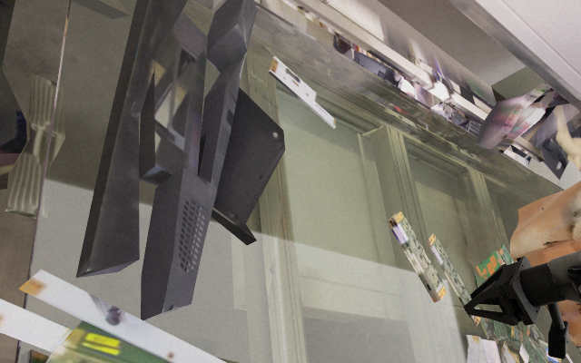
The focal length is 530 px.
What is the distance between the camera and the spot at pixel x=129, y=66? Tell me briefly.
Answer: Maybe 597 mm.
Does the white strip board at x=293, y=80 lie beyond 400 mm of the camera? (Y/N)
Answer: Y
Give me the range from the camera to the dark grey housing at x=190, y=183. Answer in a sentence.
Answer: It's 559 mm away.
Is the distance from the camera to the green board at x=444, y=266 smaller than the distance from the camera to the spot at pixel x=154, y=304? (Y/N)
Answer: N
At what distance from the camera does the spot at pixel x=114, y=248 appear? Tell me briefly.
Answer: About 488 mm from the camera.
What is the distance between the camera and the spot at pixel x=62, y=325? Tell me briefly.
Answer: About 458 mm.
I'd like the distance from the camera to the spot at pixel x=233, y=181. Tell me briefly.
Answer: About 655 mm.
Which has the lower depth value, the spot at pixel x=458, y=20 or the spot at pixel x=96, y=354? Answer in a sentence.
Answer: The spot at pixel x=96, y=354 is nearer.
